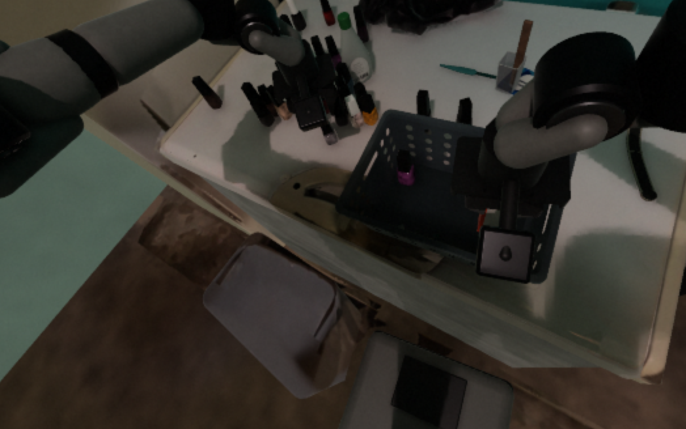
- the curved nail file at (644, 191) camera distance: 45 centimeters
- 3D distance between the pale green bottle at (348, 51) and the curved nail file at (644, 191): 55 centimeters
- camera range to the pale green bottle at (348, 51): 62 centimeters
